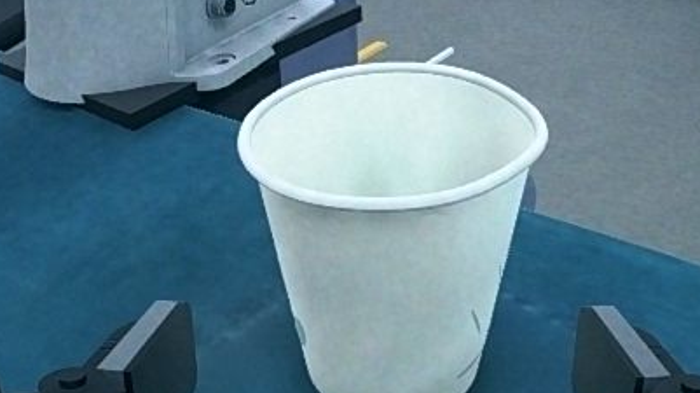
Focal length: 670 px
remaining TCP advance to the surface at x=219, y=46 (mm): 260
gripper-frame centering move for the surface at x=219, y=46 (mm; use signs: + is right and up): -102, 68
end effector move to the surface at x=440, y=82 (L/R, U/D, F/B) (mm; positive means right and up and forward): 16, 54, 53
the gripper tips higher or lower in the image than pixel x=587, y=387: higher
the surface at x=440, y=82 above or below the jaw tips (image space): above
